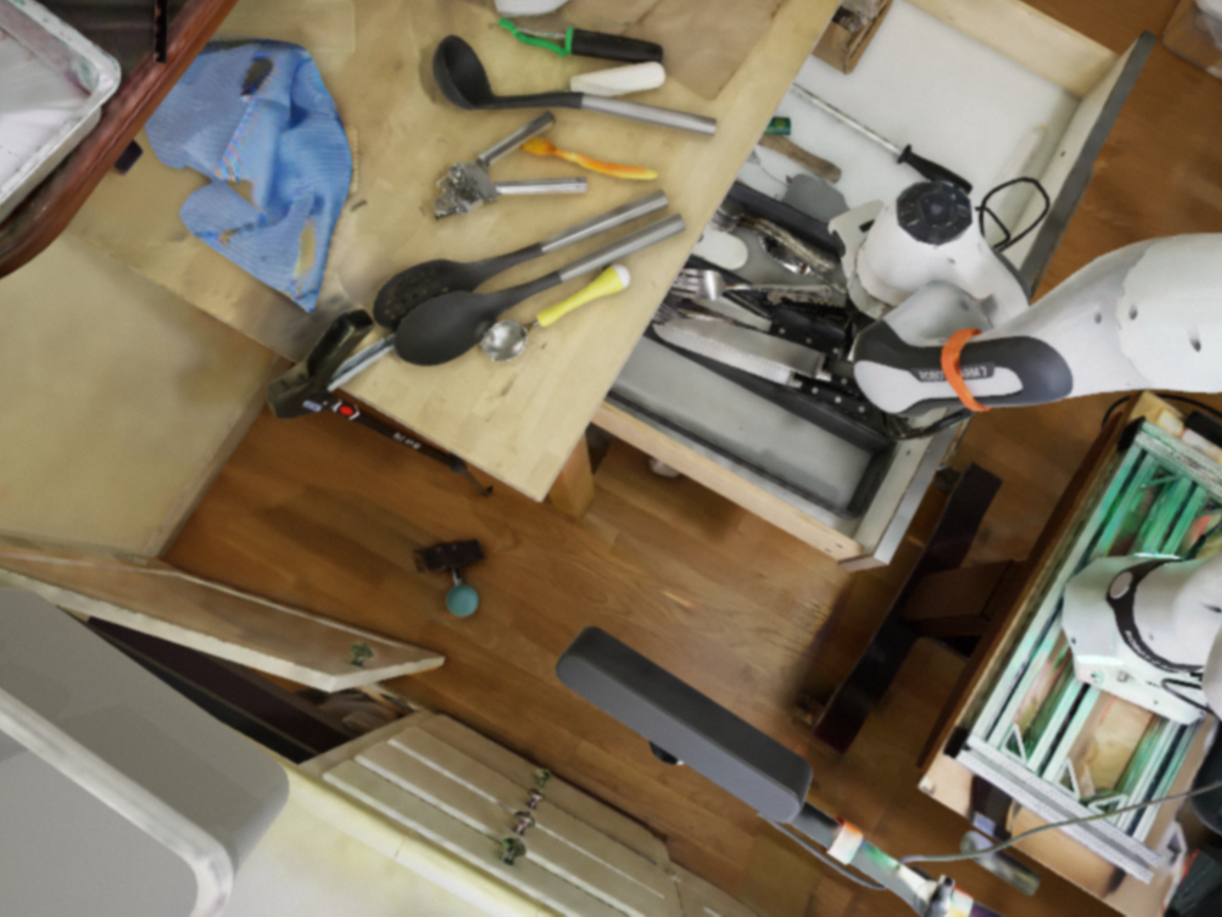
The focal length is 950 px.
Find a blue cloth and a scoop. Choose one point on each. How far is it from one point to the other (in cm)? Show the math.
Blue cloth: at (283, 154), depth ≈ 104.5 cm
Scoop: at (496, 338), depth ≈ 105.4 cm
Gap across the image ≈ 30.8 cm
Depth gap = 105.4 - 104.5 = 0.9 cm
Distance = sqrt(gap across the image^2 + depth gap^2) = sqrt(30.8^2 + 0.9^2) = 30.8 cm
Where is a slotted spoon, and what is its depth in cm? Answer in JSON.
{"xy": [608, 220], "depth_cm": 106.5}
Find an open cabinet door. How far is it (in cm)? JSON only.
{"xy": [377, 657], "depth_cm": 143.8}
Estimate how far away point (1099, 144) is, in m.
1.199
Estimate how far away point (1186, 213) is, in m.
2.148
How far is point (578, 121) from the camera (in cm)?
111.2
